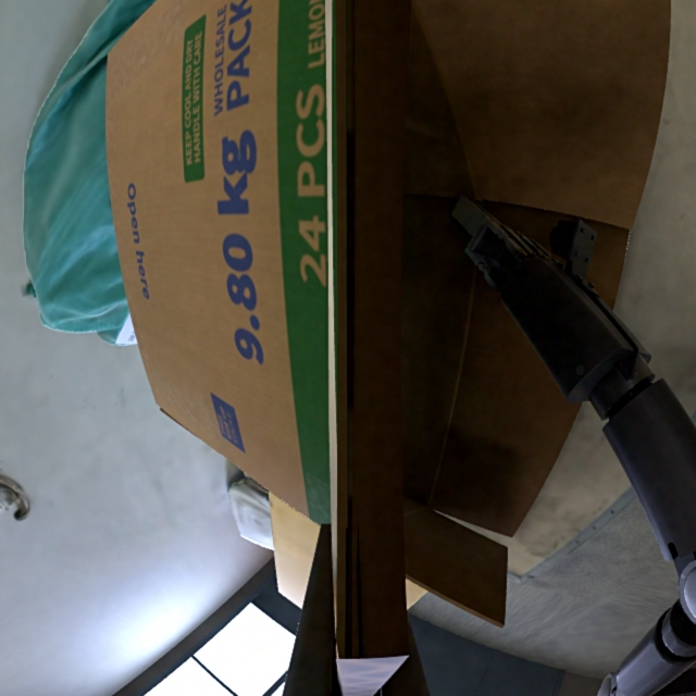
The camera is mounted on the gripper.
Input: What depth does the camera see the spot at 235,455 at? Reply in plain English.
Output: The camera is separated from the spot at 235,455 by 0.302 m.
Input: Is the spot at 303,171 further away from the camera than the spot at 415,438? (Y/N)
Output: N
Input: Depth-wise, the spot at 559,156 or the spot at 317,233: which comes first? Reply in plain English.
Output: Comparing the spot at 559,156 and the spot at 317,233, the smaller distance from the camera belongs to the spot at 317,233.
